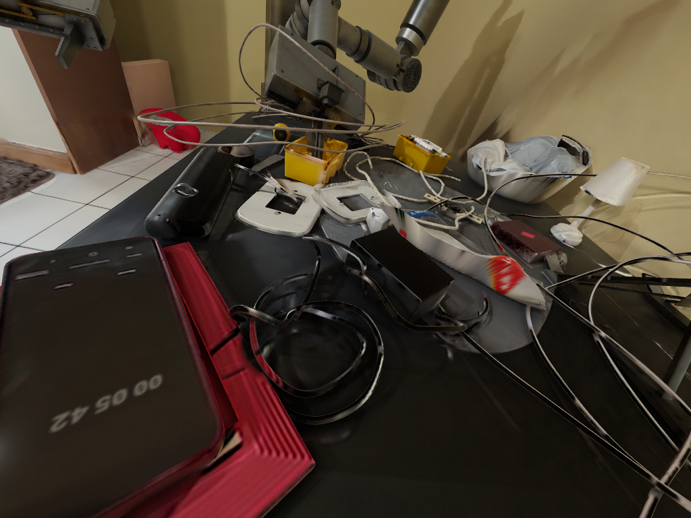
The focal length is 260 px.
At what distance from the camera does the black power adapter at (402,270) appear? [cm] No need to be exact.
Approximately 21 cm
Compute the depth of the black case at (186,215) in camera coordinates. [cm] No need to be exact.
Approximately 23 cm
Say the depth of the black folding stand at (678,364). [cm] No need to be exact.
Approximately 21 cm
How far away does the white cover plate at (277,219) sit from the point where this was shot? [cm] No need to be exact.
Approximately 29 cm
